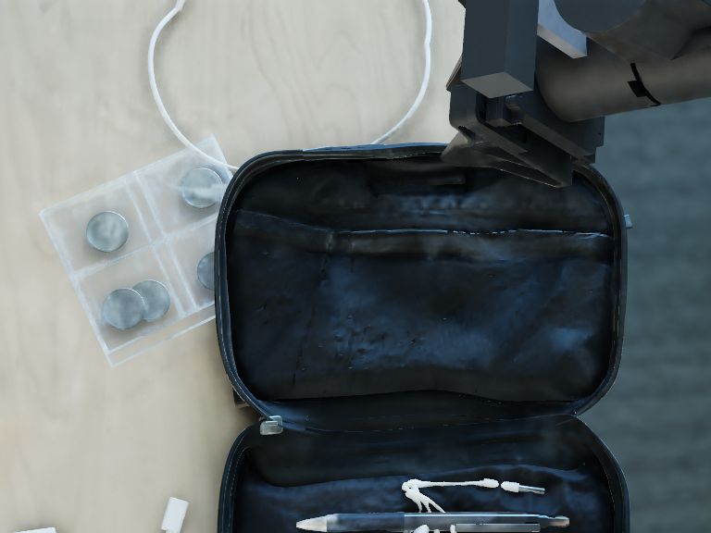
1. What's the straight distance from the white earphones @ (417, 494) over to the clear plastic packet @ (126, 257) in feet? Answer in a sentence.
The distance separating the white earphones @ (417, 494) and the clear plastic packet @ (126, 257) is roughly 0.7 feet.
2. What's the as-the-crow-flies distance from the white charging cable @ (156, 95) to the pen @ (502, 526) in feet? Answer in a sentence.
As the crow flies, the white charging cable @ (156, 95) to the pen @ (502, 526) is 1.0 feet.
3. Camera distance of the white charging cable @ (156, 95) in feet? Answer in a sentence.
The estimated depth of the white charging cable @ (156, 95) from the camera is 4.7 feet.
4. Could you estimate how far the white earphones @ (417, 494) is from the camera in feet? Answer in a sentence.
The photo places the white earphones @ (417, 494) at a depth of 4.5 feet.
